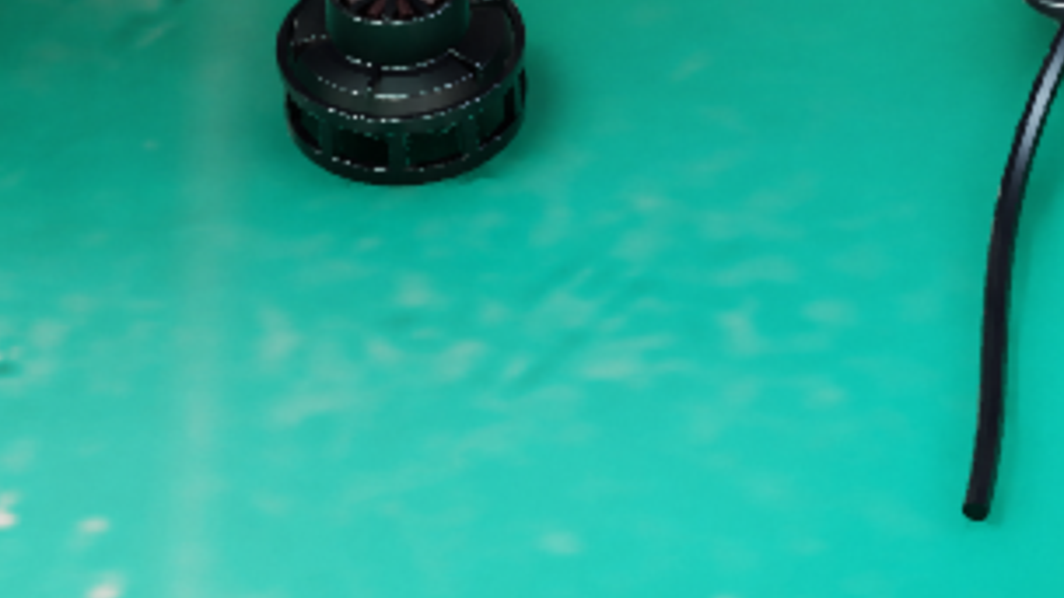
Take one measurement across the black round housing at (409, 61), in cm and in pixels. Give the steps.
True span ≈ 3.9 cm
Edge pixels: (276, 61), (525, 61)
Apparent span = 525 − 276 = 249 px
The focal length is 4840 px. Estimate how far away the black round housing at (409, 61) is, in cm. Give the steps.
Distance from the camera = focal length × true span / apparent span = 4840 × 3.9 / 249 = 75.8 cm
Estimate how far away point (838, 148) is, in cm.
75.1
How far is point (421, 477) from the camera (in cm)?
70.0
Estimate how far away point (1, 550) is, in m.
0.692
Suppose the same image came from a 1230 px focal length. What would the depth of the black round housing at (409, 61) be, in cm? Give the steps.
Distance from the camera = focal length × true span / apparent span = 1230 × 3.9 / 249 = 19.3 cm
